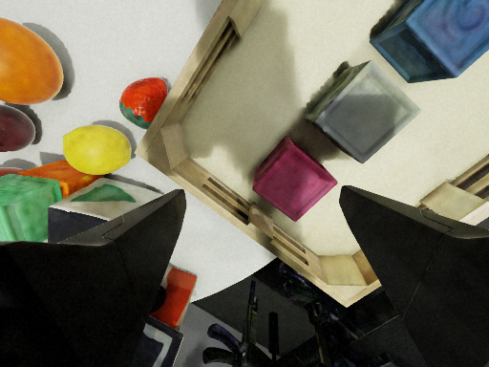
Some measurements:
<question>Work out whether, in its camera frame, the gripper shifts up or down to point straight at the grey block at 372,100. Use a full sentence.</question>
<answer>From the wrist cam's viewpoint, getting the tool on the grey block at 372,100 means going up.</answer>
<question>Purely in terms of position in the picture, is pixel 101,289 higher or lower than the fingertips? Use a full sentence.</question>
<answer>Pixel 101,289 is lower in the picture.</answer>
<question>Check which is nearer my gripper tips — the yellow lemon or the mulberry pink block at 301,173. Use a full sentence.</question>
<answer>Comparing distances from the fingertips to the yellow lemon and to the mulberry pink block at 301,173, the shorter one belongs to the mulberry pink block.</answer>
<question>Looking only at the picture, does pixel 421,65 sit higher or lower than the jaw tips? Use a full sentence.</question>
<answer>Pixel 421,65 is higher in the picture.</answer>
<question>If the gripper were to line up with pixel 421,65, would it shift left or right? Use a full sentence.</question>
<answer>Horizontally, pixel 421,65 is offset from the gripper to the right.</answer>
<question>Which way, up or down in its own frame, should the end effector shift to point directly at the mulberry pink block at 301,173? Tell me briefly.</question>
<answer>Go down.</answer>
